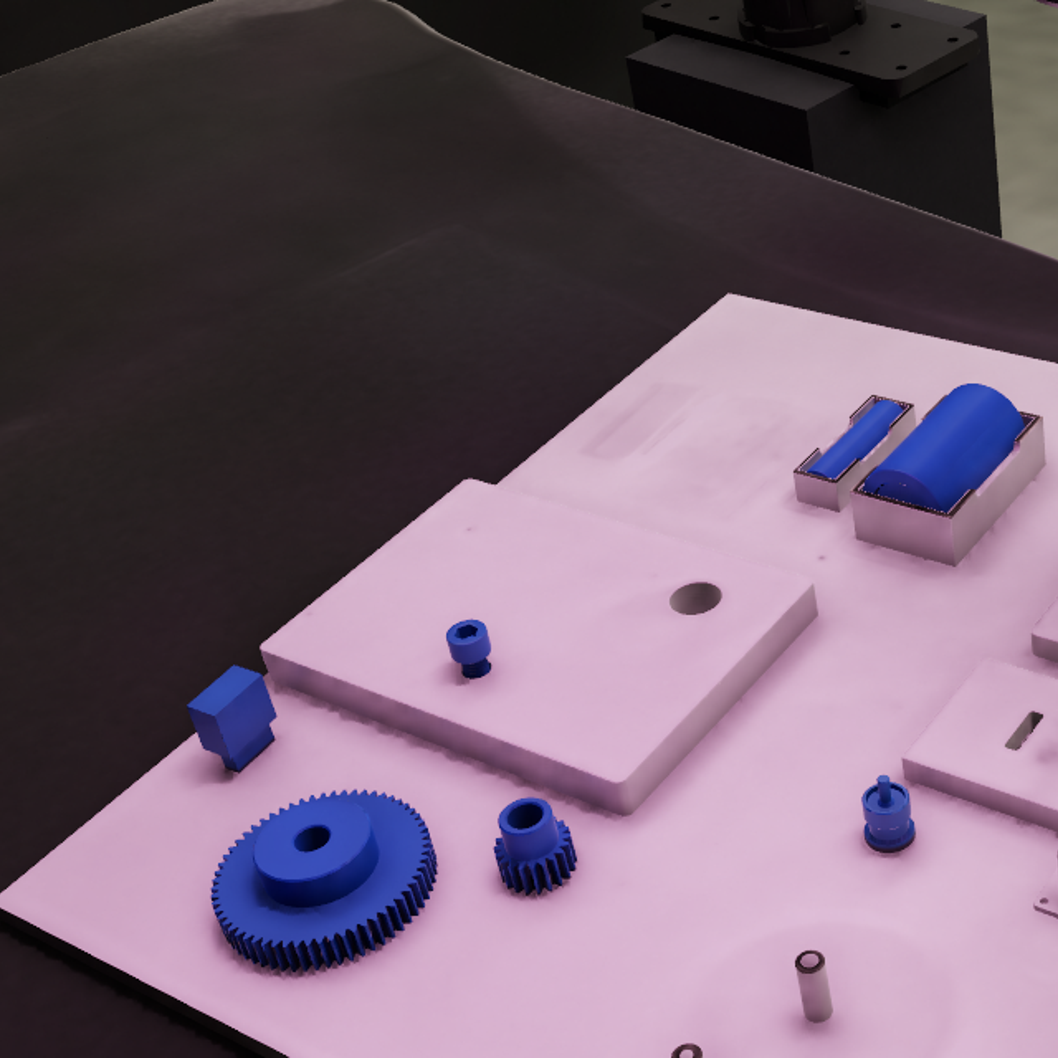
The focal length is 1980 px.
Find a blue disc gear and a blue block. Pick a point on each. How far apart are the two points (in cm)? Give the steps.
Blue disc gear: pixel (323, 872), depth: about 54.4 cm
Blue block: pixel (223, 721), depth: about 60.0 cm
Difference across the image: about 5.7 cm
Depth difference = 60.0 - 54.4 = 5.6 cm
Total distance = sqrt(difference across the image^2 + depth difference^2) = sqrt(5.7^2 + 5.6^2) = 8.0 cm
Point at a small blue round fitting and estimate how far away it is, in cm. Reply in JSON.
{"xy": [883, 832], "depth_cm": 55.0}
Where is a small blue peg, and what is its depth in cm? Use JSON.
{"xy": [471, 647], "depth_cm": 60.8}
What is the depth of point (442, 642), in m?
0.634
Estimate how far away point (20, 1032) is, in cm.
54.7
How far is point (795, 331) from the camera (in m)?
0.797
